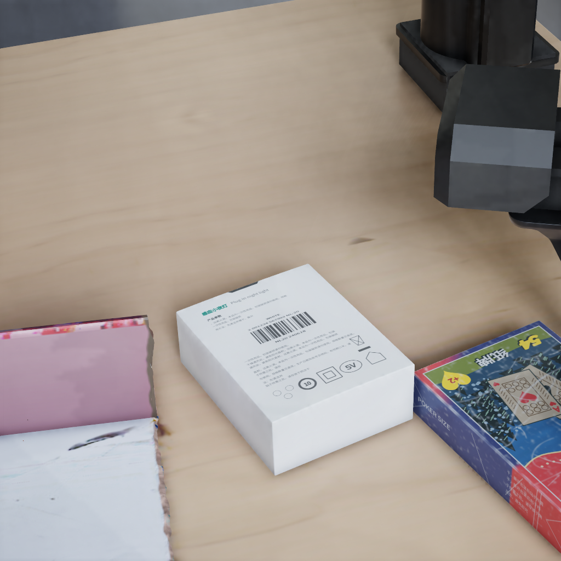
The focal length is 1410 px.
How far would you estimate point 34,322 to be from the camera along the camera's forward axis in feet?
1.886

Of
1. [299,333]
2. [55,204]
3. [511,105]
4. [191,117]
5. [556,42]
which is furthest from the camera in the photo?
[556,42]

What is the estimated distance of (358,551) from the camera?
1.533ft

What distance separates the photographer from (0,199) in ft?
2.143

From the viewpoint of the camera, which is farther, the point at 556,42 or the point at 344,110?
the point at 556,42

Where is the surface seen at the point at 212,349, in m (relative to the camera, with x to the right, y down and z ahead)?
(-0.025, 0.025, 0.516)

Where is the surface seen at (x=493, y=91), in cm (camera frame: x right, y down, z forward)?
(7.4, -6.5, 48.7)

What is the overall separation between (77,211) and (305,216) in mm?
104

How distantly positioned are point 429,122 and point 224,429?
0.244 meters

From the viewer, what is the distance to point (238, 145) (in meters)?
0.687

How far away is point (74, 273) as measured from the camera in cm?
60.3

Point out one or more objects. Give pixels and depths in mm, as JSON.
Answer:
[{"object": "white carton box", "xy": [287, 345], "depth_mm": 516}]

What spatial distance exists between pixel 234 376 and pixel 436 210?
0.559 ft

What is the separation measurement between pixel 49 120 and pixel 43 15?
1.075 meters

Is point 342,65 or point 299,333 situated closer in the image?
point 299,333

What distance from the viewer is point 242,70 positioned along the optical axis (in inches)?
29.59

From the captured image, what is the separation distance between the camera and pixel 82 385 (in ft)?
1.668

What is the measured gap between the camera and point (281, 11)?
0.810 metres
